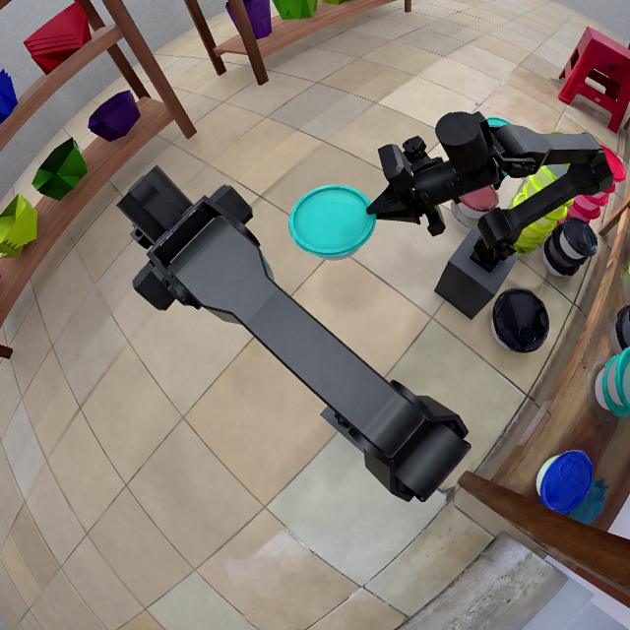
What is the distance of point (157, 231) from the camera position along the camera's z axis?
26.2 cm

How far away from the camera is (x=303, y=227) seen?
0.50 metres

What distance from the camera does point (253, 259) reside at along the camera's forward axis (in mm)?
227

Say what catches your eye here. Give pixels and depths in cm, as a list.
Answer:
- red plastic stool [574,79]: 92.0 cm

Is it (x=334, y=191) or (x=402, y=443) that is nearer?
(x=402, y=443)

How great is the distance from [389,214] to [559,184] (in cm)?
35.8

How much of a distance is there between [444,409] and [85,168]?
1621mm

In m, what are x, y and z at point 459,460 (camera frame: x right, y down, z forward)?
(0.124, 0.125, 0.234)

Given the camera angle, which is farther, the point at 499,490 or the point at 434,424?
the point at 499,490

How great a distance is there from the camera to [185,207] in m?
0.27

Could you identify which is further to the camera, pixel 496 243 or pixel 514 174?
pixel 496 243

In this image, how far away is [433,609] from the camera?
1.796 feet

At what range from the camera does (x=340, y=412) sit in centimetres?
19.9

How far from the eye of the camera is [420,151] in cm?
41.2

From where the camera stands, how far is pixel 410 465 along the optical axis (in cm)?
23.3

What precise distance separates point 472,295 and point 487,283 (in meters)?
0.07

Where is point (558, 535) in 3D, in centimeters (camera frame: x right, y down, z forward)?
(31.1, 28.2, 24.7)

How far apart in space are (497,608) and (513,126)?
1.00 metres
